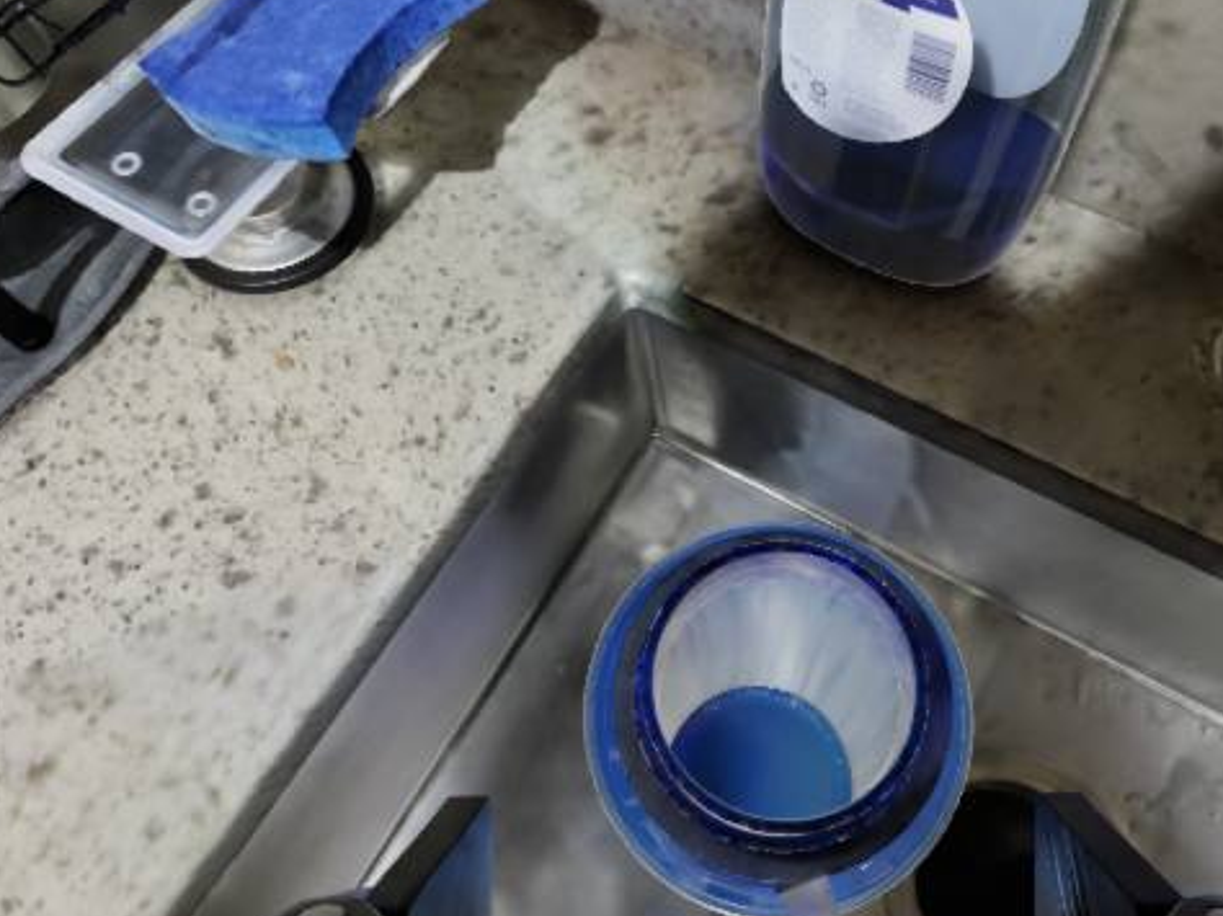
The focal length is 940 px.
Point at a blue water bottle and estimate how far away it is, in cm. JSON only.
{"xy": [801, 723], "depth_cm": 45.1}
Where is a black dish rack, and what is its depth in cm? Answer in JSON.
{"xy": [104, 117], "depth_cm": 32.2}
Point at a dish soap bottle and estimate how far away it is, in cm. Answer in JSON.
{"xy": [979, 19], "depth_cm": 26.2}
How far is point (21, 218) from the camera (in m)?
0.391
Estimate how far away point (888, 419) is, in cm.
37.2
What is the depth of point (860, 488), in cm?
44.8
